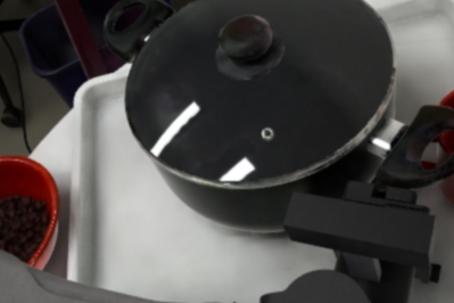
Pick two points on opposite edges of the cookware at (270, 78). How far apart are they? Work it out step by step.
True span ~ 24.0 cm
Opposite edges: (129, 126), (392, 38)
Span in pixels = sqrt((392 - 129)**2 + (126 - 38)**2) = 277 px
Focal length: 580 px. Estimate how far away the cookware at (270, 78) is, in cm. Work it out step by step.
Distance from the camera = focal length * true span / span in pixels = 580 * 24.0 / 277 = 50.3 cm
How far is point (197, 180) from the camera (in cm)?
46.4
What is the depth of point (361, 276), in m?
0.409
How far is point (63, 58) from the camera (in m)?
1.634
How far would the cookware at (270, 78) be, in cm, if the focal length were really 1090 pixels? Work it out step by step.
Distance from the camera = focal length * true span / span in pixels = 1090 * 24.0 / 277 = 94.4 cm
